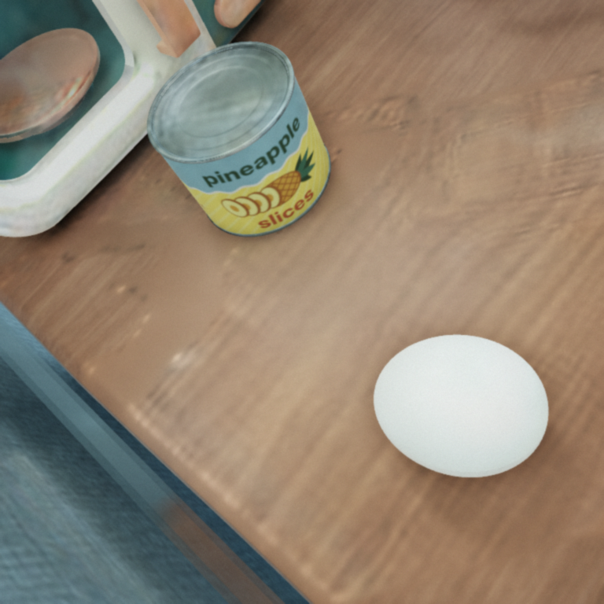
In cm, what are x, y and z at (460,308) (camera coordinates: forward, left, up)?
(22.1, -5.9, -0.2)

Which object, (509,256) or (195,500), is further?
(195,500)

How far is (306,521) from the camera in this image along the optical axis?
0.202 meters

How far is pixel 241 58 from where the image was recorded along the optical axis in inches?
9.82

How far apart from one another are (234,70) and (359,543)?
0.188 metres

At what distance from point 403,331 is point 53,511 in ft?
0.599

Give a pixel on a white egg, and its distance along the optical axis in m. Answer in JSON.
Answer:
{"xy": [495, 399], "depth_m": 0.161}

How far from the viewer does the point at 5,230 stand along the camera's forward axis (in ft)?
0.916

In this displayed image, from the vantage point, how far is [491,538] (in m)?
0.181

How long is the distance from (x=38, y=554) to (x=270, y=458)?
0.353ft

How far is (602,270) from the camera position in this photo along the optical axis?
210 millimetres

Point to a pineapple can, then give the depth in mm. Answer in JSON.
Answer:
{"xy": [241, 178], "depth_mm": 235}

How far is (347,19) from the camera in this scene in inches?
12.66

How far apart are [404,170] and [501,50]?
3.02 inches

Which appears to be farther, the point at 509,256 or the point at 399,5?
the point at 399,5

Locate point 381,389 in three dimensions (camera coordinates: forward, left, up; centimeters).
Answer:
(18.0, -2.4, -2.6)

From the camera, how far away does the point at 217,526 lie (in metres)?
0.358

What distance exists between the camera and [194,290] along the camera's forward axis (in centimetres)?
26.5

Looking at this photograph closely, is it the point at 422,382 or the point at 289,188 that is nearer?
the point at 422,382
